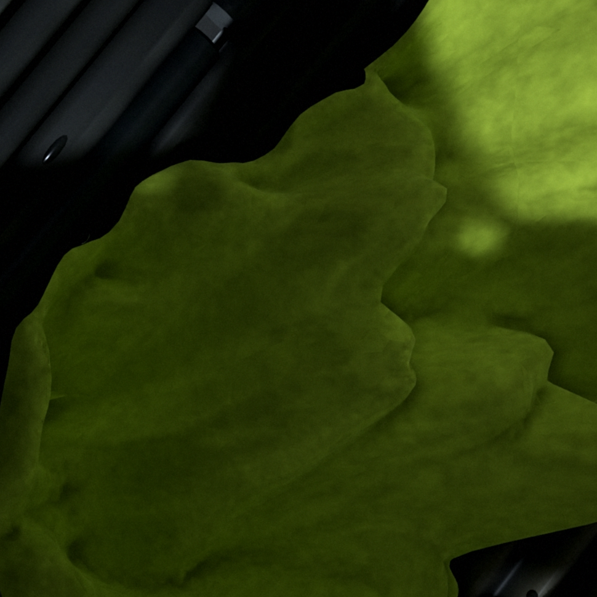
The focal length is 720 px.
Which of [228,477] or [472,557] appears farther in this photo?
[472,557]

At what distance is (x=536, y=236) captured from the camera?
0.328 ft

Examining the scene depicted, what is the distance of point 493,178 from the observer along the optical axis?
10.3 cm

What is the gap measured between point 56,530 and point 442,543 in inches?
2.30

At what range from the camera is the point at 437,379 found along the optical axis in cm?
9.1

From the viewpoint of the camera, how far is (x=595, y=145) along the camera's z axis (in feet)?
0.326

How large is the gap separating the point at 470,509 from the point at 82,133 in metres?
0.087

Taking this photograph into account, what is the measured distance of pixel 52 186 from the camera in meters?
0.124

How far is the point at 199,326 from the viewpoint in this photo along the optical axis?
107 millimetres

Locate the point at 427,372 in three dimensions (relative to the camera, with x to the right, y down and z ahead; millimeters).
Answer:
(17, 10, 93)

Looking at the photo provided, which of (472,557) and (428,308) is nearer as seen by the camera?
(428,308)

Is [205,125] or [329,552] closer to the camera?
[329,552]

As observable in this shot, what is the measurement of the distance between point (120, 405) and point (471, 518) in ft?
0.190

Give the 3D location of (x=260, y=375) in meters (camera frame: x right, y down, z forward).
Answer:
(-0.005, 0.010, 0.097)

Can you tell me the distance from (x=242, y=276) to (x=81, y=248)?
2.3 cm

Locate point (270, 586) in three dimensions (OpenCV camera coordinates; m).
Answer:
(-0.004, 0.042, 0.105)

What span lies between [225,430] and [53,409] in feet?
0.138

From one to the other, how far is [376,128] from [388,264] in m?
0.029

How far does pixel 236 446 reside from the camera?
0.098 m

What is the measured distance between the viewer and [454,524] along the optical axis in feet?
0.321

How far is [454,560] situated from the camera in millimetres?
134
